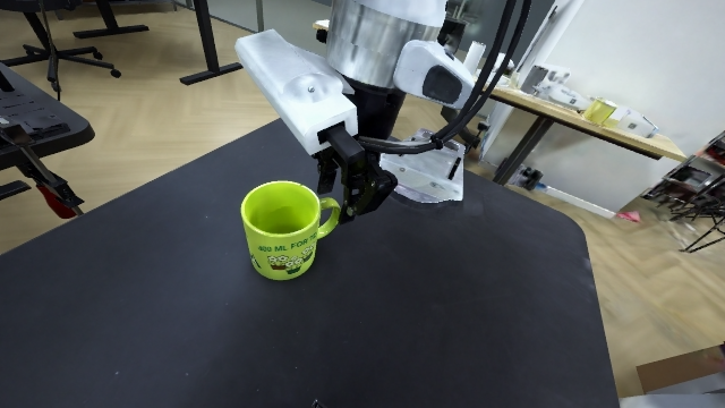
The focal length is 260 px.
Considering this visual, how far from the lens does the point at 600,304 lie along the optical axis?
1331 mm

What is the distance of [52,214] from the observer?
1.096 metres

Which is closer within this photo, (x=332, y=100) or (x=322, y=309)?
(x=332, y=100)

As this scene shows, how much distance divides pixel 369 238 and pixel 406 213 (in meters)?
0.093

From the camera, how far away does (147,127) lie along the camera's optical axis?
5.276 feet

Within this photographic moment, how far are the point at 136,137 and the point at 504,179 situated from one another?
2244 millimetres

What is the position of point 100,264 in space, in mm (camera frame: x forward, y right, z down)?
(299, -305, 71)

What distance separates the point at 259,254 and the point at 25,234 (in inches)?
56.10

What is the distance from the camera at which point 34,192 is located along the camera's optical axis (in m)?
1.153

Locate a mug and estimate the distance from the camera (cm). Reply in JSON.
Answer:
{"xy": [283, 212], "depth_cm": 35.1}

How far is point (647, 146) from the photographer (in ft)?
3.683

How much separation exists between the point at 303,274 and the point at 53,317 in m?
0.245

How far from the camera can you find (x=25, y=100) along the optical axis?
425 millimetres

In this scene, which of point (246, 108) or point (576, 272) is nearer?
point (576, 272)

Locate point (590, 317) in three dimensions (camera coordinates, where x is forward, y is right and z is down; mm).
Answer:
(379, 337, 168)

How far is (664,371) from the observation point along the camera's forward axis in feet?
3.334

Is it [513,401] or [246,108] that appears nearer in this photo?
[513,401]

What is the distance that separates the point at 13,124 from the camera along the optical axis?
339 millimetres
